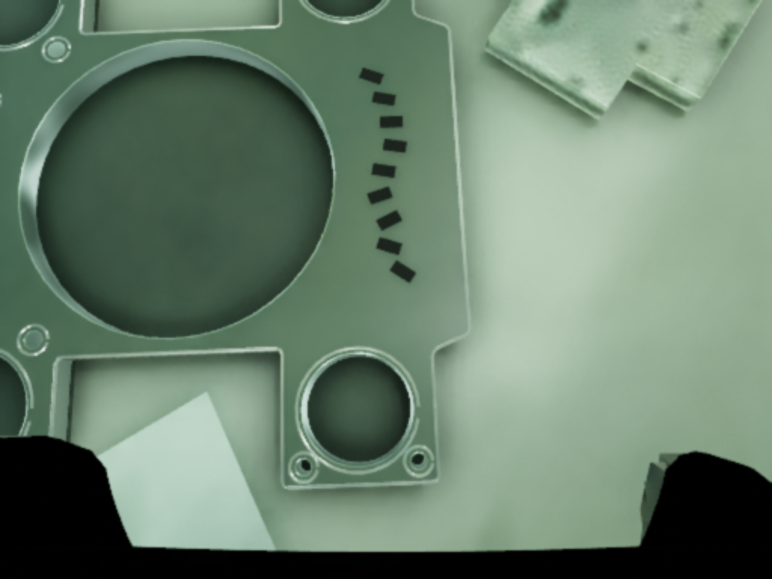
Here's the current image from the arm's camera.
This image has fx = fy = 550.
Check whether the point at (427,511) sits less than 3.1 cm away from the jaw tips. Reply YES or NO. NO.
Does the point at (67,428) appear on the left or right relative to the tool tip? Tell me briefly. I'm going with left.
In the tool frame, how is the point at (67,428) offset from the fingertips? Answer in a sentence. It's 7.8 cm to the left, 1.3 cm down and 4.8 cm forward.
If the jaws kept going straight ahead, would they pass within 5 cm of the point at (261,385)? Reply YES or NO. YES.
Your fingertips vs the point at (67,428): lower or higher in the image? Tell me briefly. The fingertips are lower in the image.
